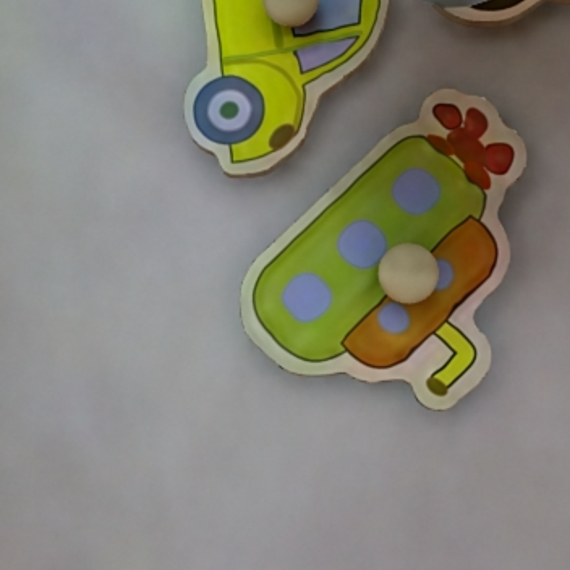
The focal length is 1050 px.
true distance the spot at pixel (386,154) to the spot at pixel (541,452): 71mm
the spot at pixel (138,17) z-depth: 242mm
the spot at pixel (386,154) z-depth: 228mm
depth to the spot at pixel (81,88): 241mm
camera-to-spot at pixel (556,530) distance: 217mm
